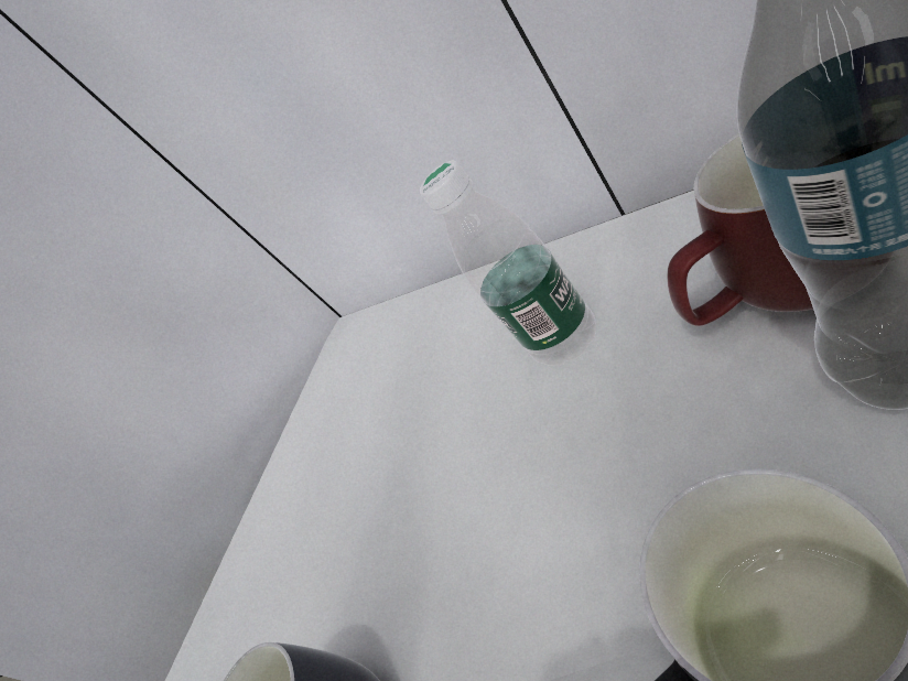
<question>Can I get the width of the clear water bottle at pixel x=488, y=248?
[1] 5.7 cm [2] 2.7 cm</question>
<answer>[1] 5.7 cm</answer>
